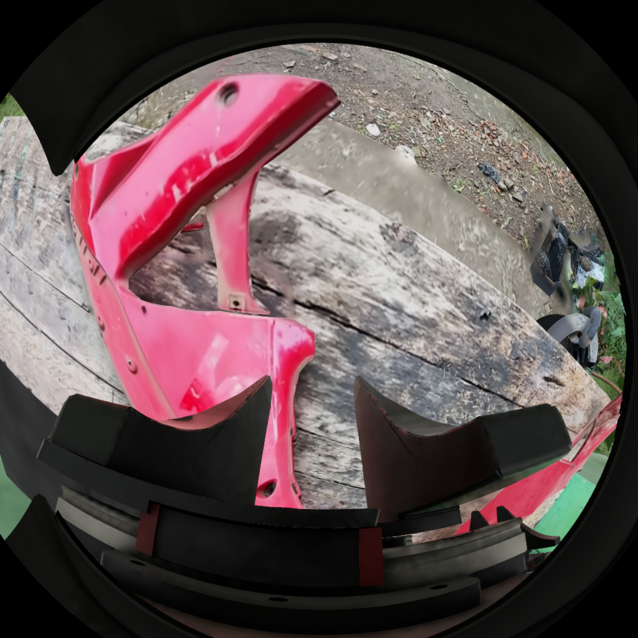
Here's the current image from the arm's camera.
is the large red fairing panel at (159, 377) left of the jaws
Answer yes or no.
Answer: yes
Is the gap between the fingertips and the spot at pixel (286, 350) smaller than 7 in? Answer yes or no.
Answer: yes
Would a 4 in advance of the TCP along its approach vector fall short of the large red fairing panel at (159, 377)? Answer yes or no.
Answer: no
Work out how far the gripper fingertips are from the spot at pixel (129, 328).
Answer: 8.2 in
